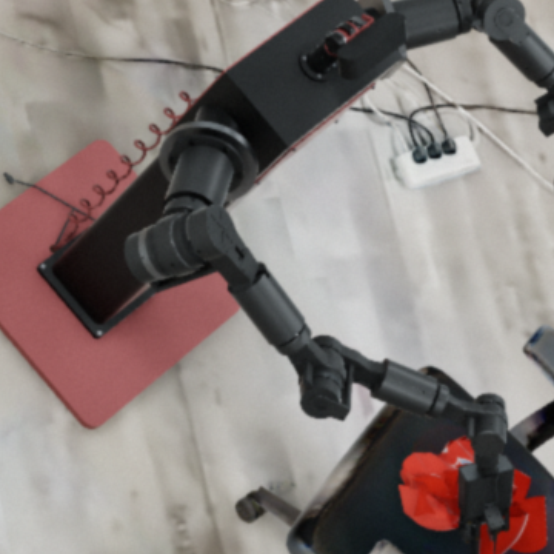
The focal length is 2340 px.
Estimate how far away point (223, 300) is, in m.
4.935
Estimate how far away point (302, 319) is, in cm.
383.4
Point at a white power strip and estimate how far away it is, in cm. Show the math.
Position in the image: (442, 159)
Opposite edges: (432, 143), (443, 179)
Apparent size = √((443 - 432)² + (179 - 143)²) = 38 px
Physical size ≈ 8.8 cm
Distance from the camera = focal length · physical size / apparent size = 2340 · 8.8 / 38 = 541.9 cm
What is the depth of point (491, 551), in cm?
426.1
